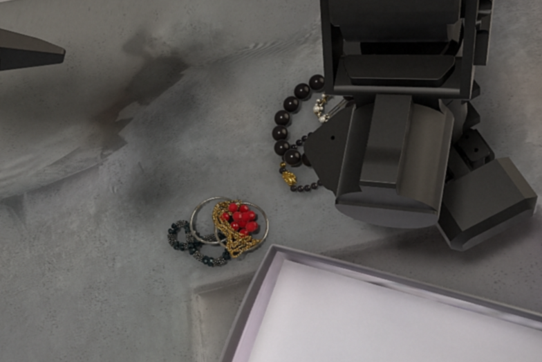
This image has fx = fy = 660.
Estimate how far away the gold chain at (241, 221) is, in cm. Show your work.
Real size ≈ 3.3 cm
Edge pixels: (222, 232), (255, 215)
Size in the image = sqrt((255 - 222)^2 + (232 - 215)^2) = 37 px
Distance from the camera = focal length * real size / size in the image = 660 * 3.3 / 37 = 58.9 cm
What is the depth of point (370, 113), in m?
0.370
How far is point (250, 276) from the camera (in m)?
0.602
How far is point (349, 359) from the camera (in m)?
0.540
